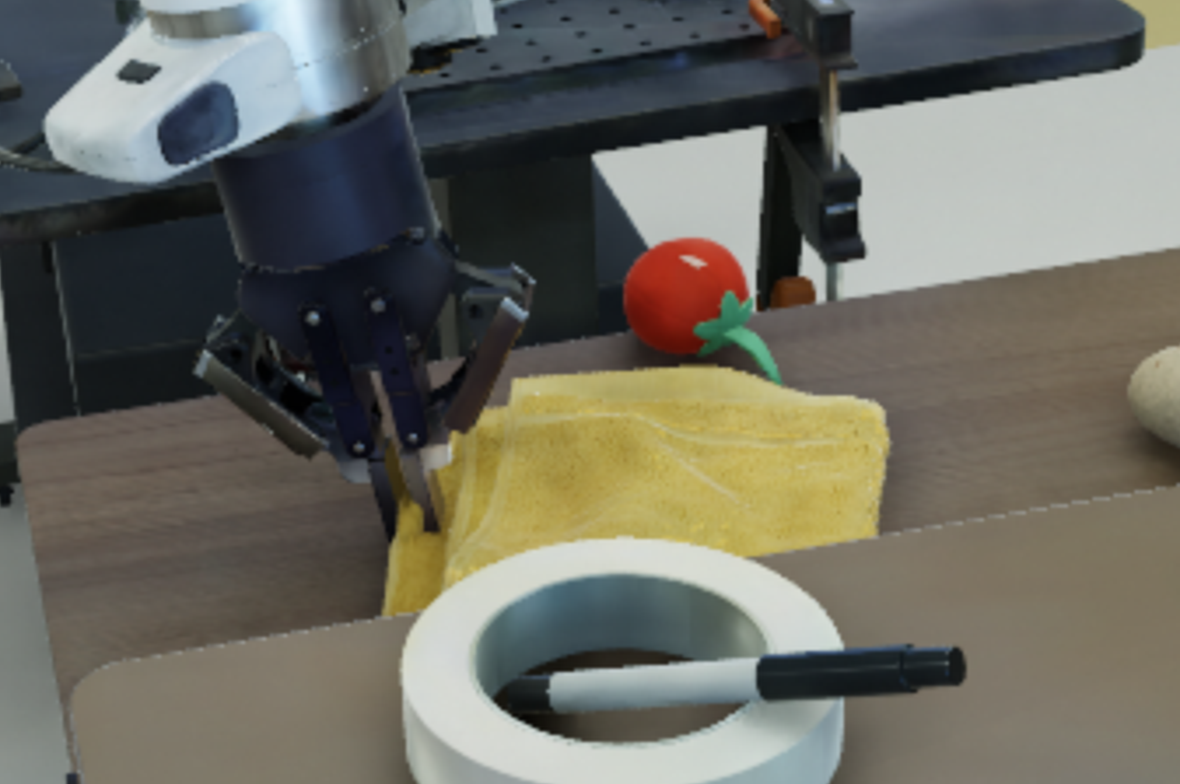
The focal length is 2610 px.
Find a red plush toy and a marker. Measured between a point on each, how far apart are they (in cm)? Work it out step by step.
Red plush toy: at (698, 278), depth: about 111.2 cm
Marker: at (519, 698), depth: about 68.9 cm
Difference across the image: about 17.9 cm
Depth difference = 111.2 - 68.9 = 42.3 cm
Straight-line distance = sqrt(difference across the image^2 + depth difference^2) = sqrt(17.9^2 + 42.3^2) = 45.9 cm
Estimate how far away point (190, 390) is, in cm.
197.6
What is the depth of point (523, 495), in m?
1.024
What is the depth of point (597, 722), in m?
0.690
